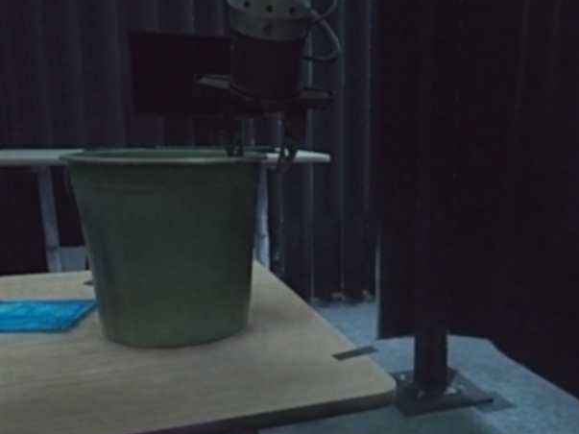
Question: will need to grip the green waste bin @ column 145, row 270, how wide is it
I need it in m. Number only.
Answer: 0.171

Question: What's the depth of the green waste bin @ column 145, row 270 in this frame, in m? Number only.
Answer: 0.632

